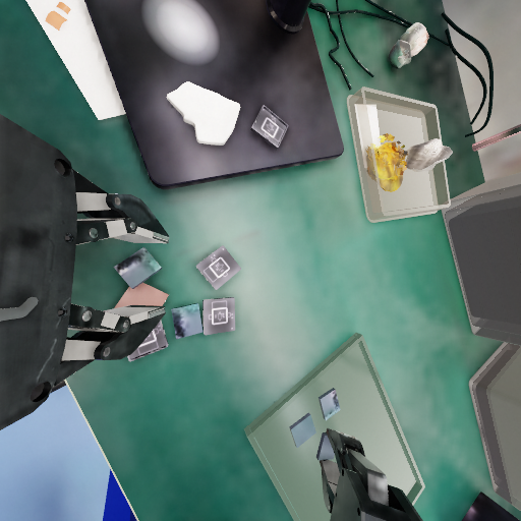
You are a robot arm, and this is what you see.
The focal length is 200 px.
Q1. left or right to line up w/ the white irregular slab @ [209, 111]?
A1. Right.

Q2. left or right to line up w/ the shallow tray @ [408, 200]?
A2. Right.

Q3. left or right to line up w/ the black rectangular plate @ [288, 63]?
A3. Right.

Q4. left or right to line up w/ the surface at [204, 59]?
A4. Right.

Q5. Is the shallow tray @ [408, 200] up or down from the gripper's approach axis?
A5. Up.

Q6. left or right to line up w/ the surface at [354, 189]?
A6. Right.

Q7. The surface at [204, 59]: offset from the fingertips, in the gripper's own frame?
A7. Right by 2.0 cm / up by 23.8 cm / forward by 4.8 cm.

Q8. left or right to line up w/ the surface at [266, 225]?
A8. Right.

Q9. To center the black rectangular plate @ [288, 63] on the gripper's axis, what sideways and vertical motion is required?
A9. Right by 11.8 cm / up by 27.8 cm.

